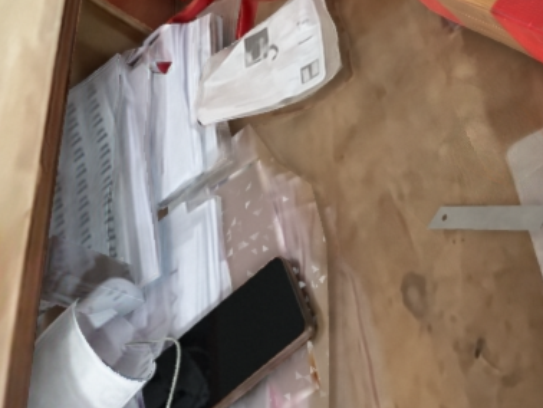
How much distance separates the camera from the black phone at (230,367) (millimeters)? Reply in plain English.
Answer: It's roughly 620 mm from the lens.
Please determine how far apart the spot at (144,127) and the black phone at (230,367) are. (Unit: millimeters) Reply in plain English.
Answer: Roughly 312 mm in a straight line.
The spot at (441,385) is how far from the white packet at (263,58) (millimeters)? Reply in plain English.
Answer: approx 381 mm
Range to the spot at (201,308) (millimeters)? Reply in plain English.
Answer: Depth: 683 mm.
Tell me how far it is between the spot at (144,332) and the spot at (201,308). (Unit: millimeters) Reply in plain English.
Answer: It's about 70 mm.
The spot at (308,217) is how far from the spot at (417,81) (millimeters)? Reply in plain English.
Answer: roughly 145 mm
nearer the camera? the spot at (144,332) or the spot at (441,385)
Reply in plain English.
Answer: The nearer one is the spot at (441,385).
